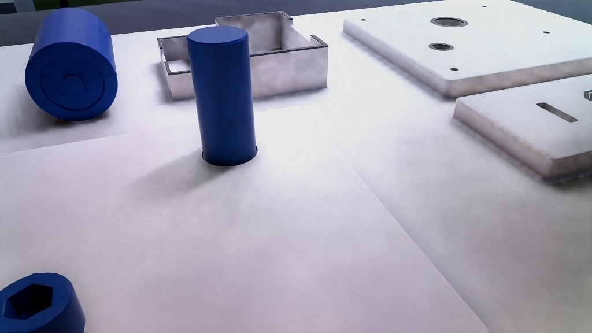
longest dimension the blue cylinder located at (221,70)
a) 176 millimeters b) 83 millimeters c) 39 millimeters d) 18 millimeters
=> c
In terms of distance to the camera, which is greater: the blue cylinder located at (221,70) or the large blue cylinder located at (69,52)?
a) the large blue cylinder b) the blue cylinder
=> a
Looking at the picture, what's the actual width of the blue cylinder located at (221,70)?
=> 16 millimeters
